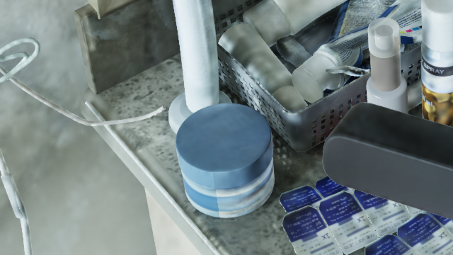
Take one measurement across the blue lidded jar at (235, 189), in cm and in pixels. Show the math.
Actual span ≈ 6.5 cm
Edge pixels: (186, 196), (273, 184)
Span in pixels = √((273 - 186)² + (196 - 184)²) = 88 px
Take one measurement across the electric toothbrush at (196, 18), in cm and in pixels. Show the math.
Actual span ≈ 2.8 cm
Edge pixels: (176, 21), (213, 17)
Span in pixels = √((213 - 176)² + (21 - 17)²) = 37 px
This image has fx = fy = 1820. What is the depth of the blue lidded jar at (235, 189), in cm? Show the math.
Depth = focal length · actual span / span in pixels = 1820 · 6.5 / 88 = 134.4 cm
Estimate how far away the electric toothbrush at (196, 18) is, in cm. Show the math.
Depth = focal length · actual span / span in pixels = 1820 · 2.8 / 37 = 137.7 cm
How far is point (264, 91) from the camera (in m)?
1.360
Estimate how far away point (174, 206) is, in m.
1.361
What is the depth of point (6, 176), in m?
1.378
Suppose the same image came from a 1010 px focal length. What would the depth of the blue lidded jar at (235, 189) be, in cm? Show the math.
Depth = focal length · actual span / span in pixels = 1010 · 6.5 / 88 = 74.6 cm
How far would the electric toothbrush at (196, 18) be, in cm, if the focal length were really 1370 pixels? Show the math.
Depth = focal length · actual span / span in pixels = 1370 · 2.8 / 37 = 103.7 cm
